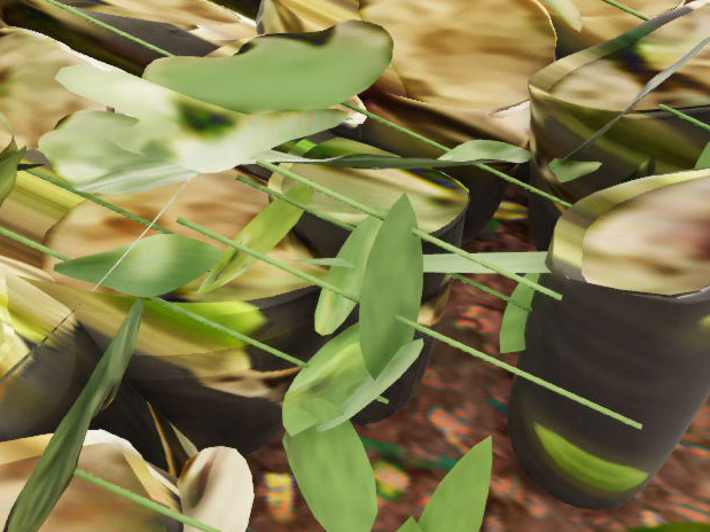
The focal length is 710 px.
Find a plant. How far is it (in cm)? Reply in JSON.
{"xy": [135, 148], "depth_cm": 23.2}
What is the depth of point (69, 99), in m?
0.403
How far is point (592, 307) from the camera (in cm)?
28.0
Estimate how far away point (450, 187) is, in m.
0.349
